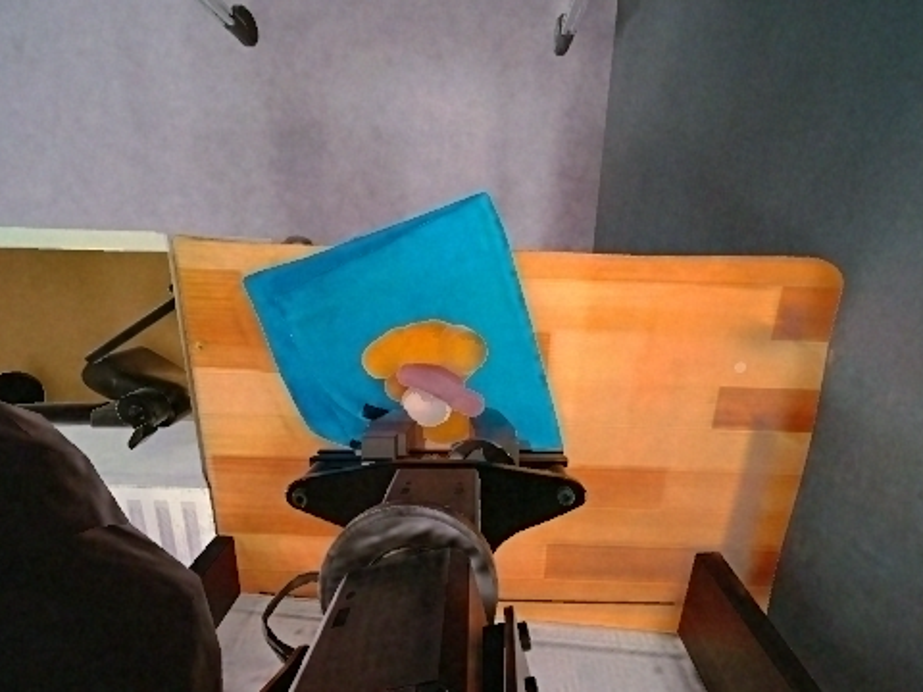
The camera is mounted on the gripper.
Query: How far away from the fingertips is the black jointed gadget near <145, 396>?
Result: approximately 251 mm
